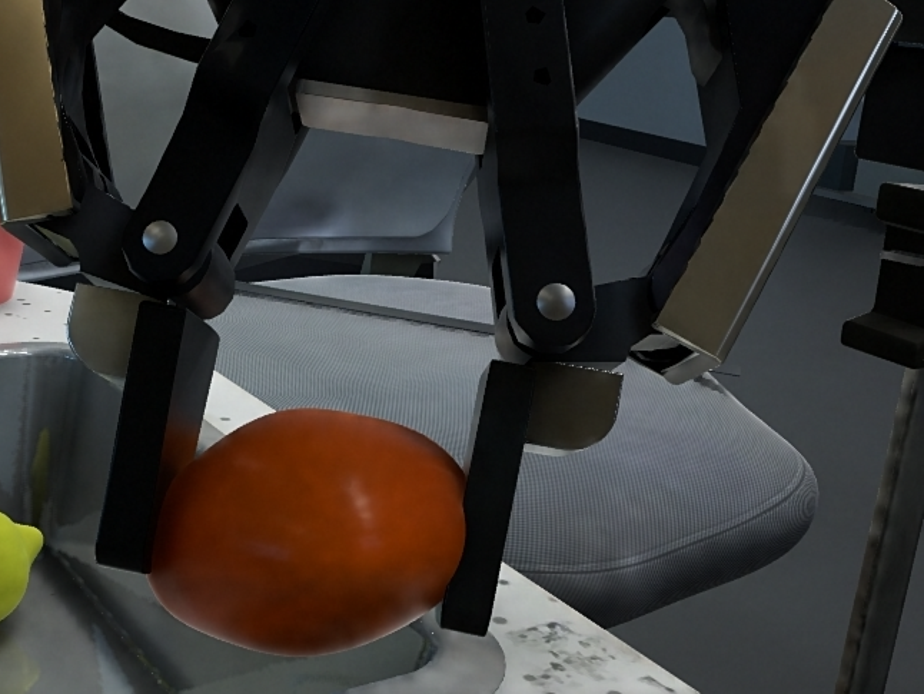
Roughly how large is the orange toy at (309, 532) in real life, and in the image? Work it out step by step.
Physical size: about 4.0 cm
Endpoints: (163, 501), (457, 565)
Apparent size = sqrt((457 - 163)^2 + (565 - 501)^2) = 301 px
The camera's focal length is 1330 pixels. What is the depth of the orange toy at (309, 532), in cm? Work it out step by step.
Distance = focal length * physical size / apparent size = 1330 * 4.0 / 301 = 17.7 cm
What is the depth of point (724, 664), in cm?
143.1
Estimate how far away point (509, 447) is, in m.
0.18
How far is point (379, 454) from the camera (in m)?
0.17
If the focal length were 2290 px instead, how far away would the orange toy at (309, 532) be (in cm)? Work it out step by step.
Distance = focal length * physical size / apparent size = 2290 * 4.0 / 301 = 30.4 cm
